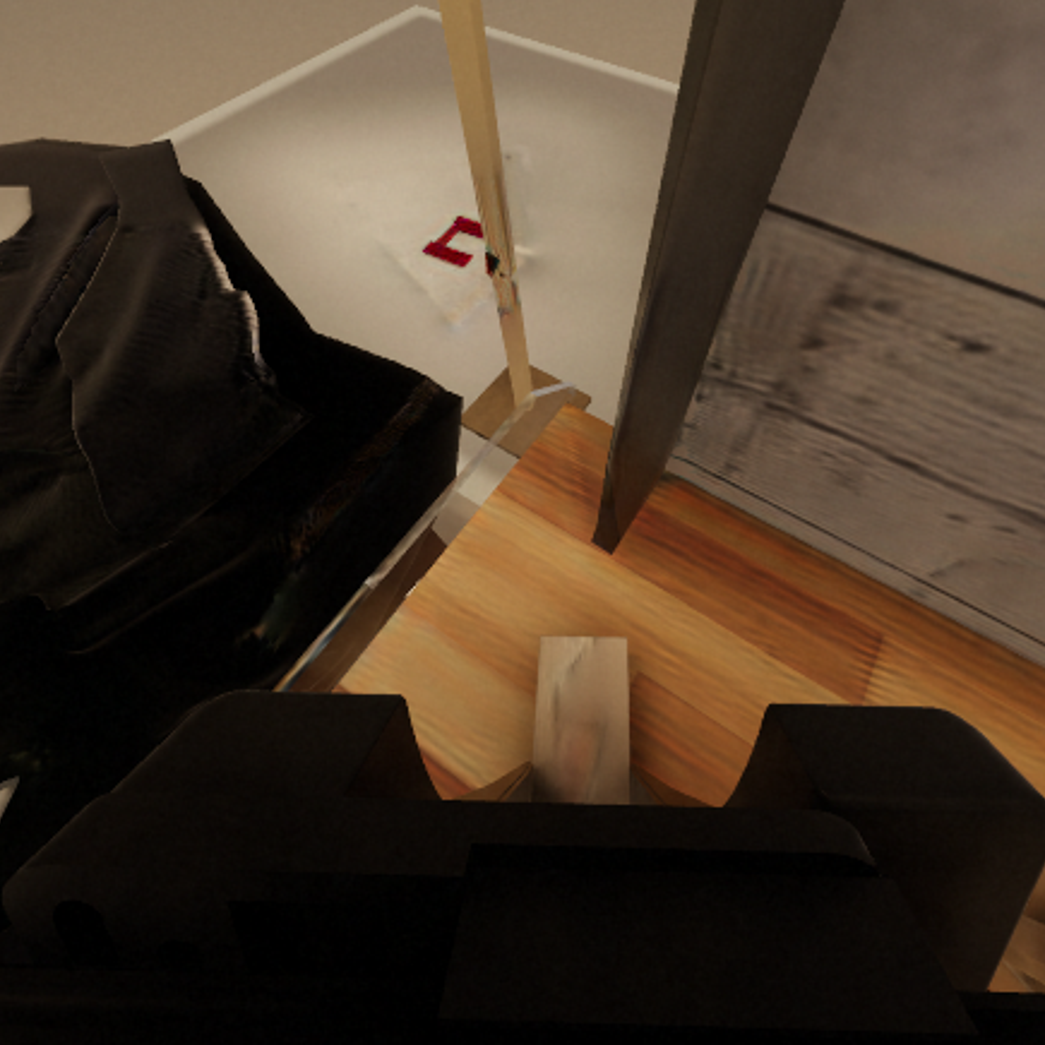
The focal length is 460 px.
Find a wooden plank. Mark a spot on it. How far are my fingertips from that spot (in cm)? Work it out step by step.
Where the fingertips would meet: at (578, 775), depth ≈ 13.9 cm
Wooden plank: at (589, 724), depth ≈ 13.9 cm
Ahead = object depth - fingertip depth = 13.9 - 13.9 = 0.0 cm
Right of the fingertips ≈ 0.3 cm
Down from the fingertips ≈ -1.5 cm
Distance = √(ahead² + right² + down²) = √(0.0² + 0.3² + (-1.5)²) = 1.5 cm
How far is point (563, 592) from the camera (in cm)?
18.1
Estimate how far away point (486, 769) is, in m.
0.154
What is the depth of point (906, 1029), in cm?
2.5
